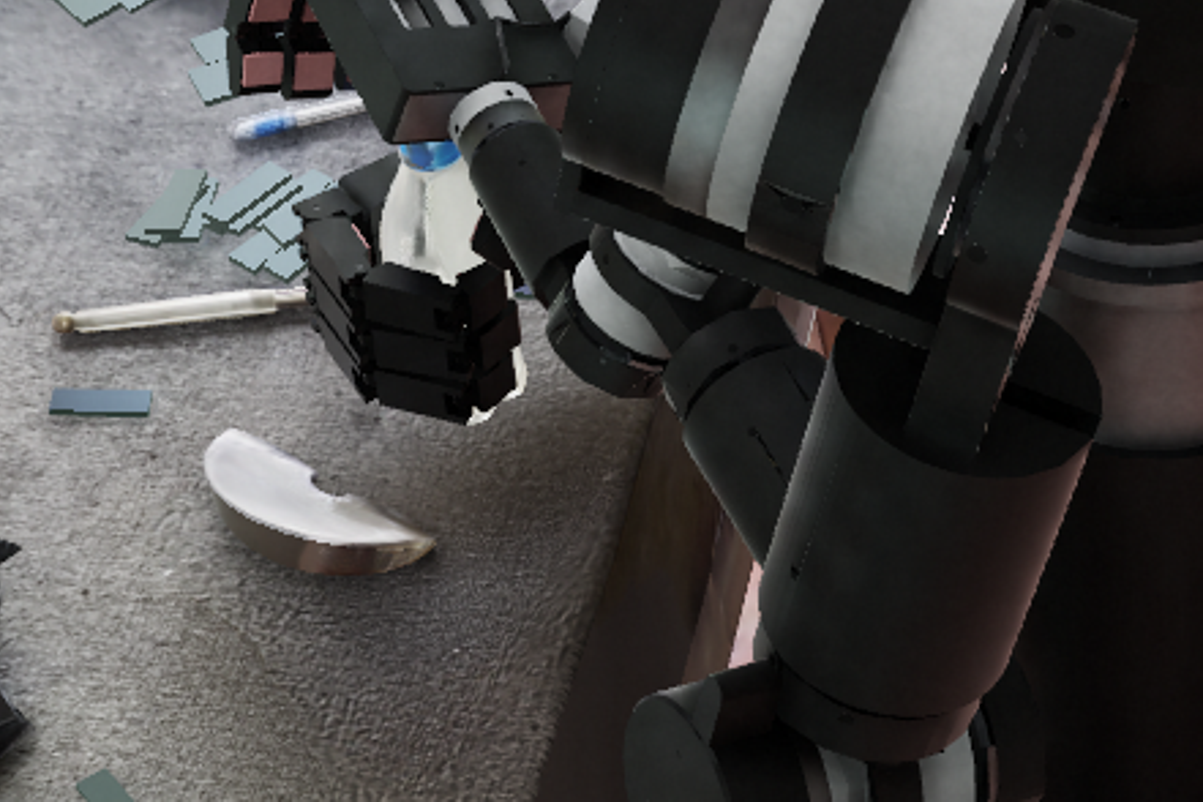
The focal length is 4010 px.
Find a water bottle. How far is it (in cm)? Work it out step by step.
Pixel: (435, 233)
Edge pixels: (428, 172), (433, 272)
Apparent span = √((433 - 428)² + (272 - 172)²) = 100 px
Physical span ≈ 5.8 cm
Distance from the camera = focal length · physical span / apparent span = 4010 · 5.8 / 100 = 232.6 cm
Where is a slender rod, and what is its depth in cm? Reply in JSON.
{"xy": [257, 301], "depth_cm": 251.7}
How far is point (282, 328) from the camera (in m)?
2.515
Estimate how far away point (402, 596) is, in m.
2.318
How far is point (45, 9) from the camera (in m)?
2.815
